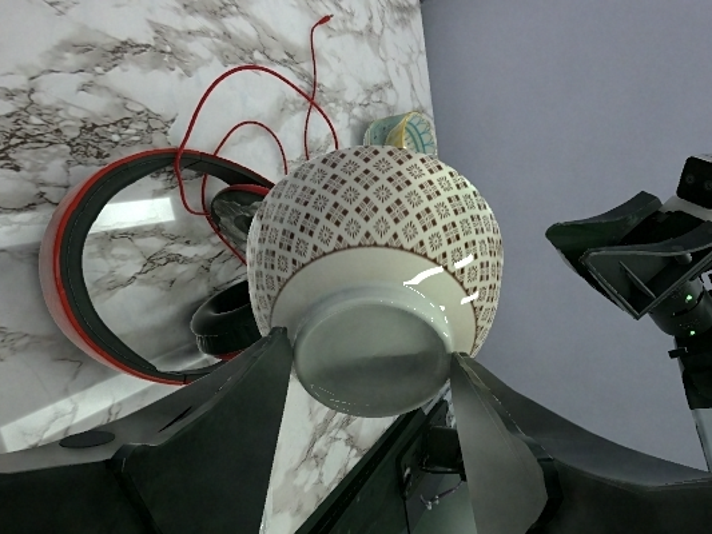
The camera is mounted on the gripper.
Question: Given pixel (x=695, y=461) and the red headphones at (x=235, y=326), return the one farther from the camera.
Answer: pixel (x=695, y=461)

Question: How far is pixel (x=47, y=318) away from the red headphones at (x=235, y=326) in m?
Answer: 0.112 m

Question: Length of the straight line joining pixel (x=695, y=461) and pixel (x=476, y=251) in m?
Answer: 0.947 m

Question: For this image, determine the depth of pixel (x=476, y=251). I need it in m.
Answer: 0.149 m

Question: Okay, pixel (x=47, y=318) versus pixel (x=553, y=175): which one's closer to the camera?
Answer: pixel (x=47, y=318)

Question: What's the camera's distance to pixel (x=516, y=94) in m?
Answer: 0.801 m

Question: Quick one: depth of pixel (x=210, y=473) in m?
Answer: 0.084 m

